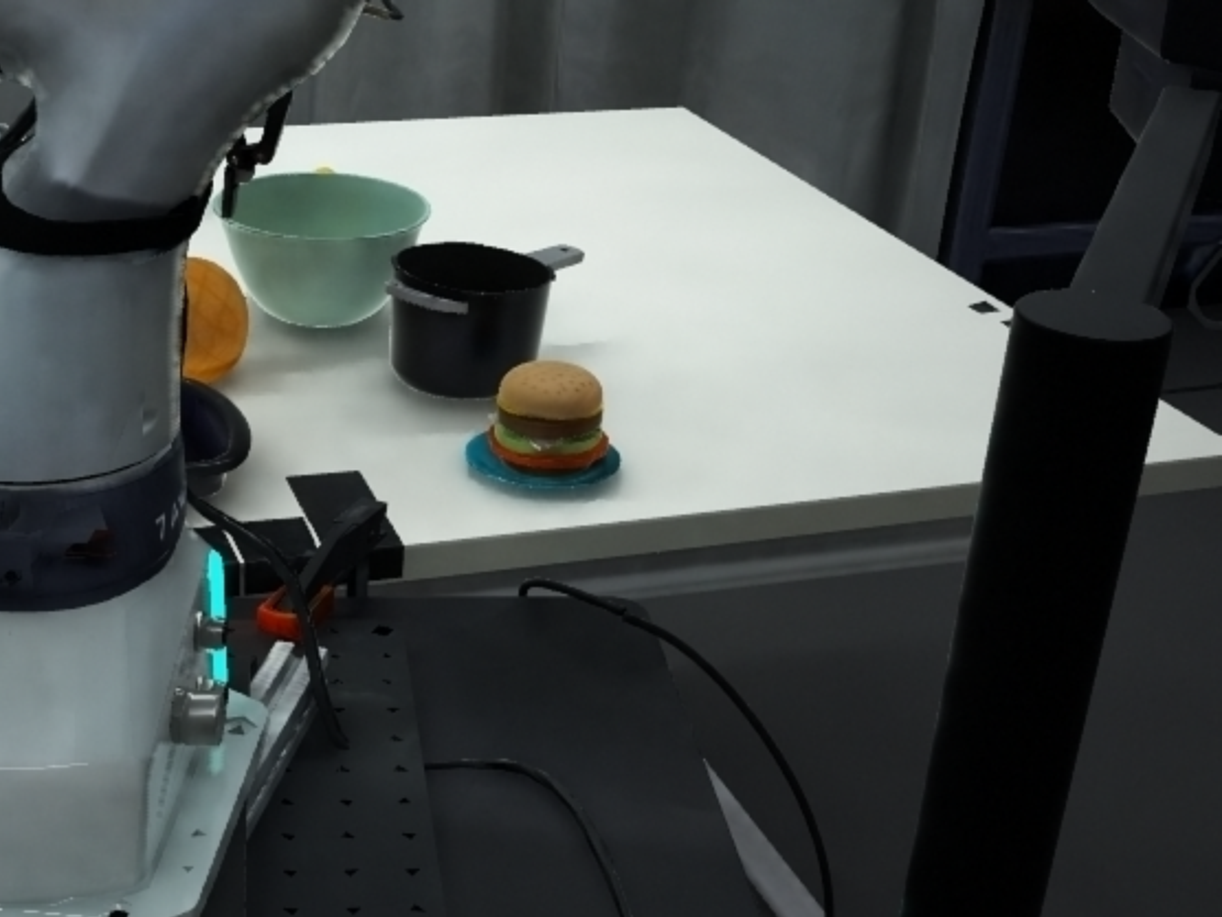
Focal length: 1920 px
Let's figure out how wide the toy hamburger is.
[A] 0.11 m
[B] 0.07 m
[C] 0.05 m
[D] 0.16 m
B
